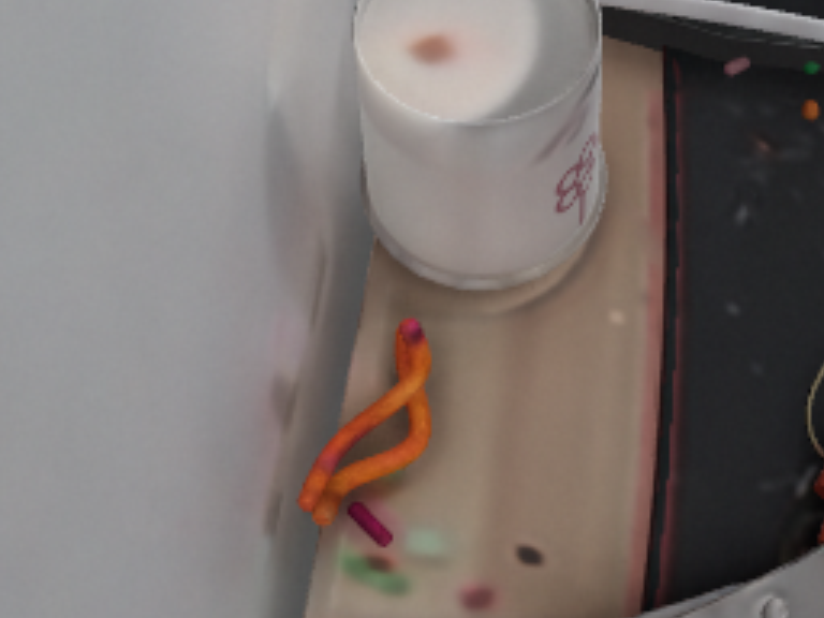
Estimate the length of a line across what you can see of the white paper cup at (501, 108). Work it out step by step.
Actual span ~ 5.0 cm
Opposite edges: (360, 112), (597, 106)
Apparent span = sqrt((597 - 360)**2 + (112 - 106)**2) = 237 px
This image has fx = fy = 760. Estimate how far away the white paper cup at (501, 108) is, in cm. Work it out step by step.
Depth = focal length * actual span / apparent span = 760 * 5.0 / 237 = 16.0 cm
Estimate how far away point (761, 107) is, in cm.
21.0
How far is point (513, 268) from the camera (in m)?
0.193
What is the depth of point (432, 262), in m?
0.195
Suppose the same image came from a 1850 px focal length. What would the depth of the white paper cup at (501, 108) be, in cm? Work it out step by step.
Depth = focal length * actual span / apparent span = 1850 * 5.0 / 237 = 39.0 cm
